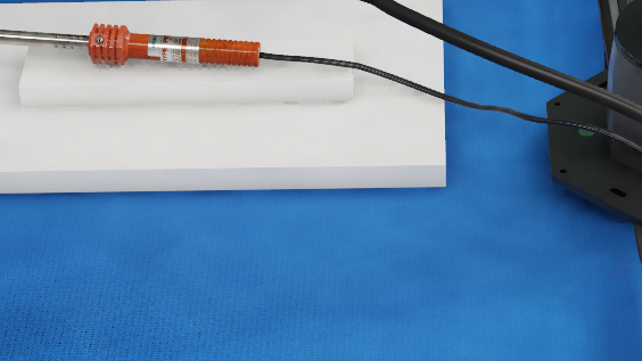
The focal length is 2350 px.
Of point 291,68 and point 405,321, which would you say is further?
point 291,68

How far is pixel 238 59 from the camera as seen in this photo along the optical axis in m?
1.532

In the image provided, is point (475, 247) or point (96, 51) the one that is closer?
point (475, 247)

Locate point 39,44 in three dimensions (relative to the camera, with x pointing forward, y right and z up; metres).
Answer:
(1.548, -0.186, 0.089)

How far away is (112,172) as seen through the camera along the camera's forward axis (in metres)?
1.474

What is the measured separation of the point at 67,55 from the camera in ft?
5.131

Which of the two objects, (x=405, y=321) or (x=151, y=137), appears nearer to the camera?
(x=405, y=321)

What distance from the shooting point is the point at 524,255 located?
1.407 meters

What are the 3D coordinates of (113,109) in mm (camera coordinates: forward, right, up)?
(1534, -136, 46)

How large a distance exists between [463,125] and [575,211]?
12.5cm

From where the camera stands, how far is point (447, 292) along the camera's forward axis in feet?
4.524

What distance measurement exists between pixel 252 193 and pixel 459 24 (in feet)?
0.822

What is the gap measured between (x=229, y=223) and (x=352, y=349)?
5.96 inches

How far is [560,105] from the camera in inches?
59.17

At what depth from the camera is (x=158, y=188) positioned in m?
1.480

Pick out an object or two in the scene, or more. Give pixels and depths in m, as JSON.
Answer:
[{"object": "red soldering iron", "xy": [150, 47], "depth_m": 1.536}, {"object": "black cord", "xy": [502, 109], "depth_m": 1.470}]

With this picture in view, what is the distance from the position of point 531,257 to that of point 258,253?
16.4 cm

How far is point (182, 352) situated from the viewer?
52.72 inches
